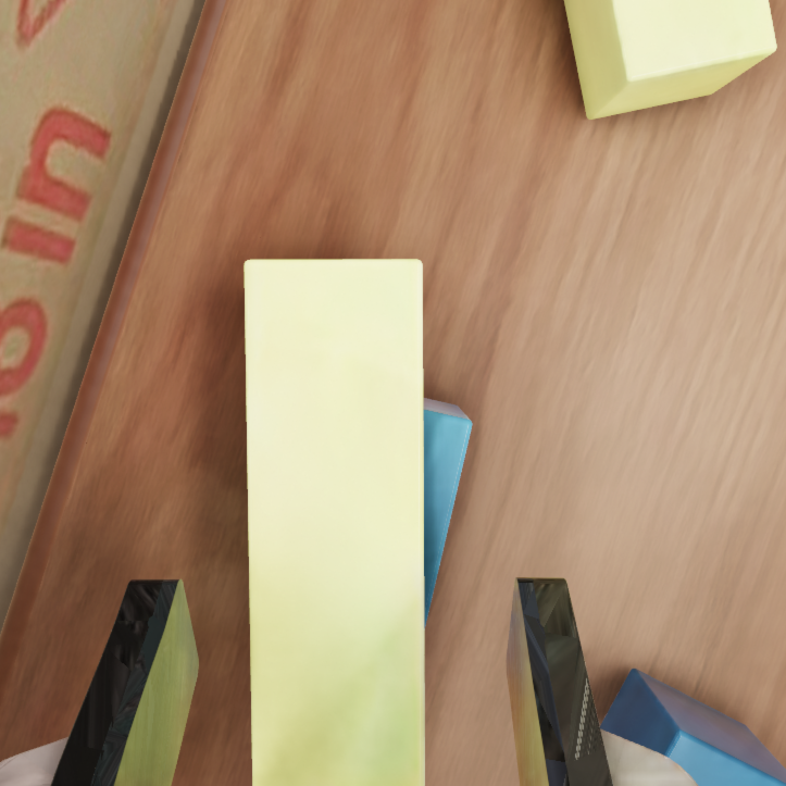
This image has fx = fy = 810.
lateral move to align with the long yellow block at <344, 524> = left 2 millimetres
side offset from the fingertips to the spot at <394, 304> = right 6 millimetres
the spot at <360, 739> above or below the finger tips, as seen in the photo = below
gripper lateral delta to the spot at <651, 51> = right 53 millimetres
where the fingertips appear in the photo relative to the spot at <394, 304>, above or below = below
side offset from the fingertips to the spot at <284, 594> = left 12 millimetres
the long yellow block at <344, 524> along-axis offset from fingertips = 13 millimetres
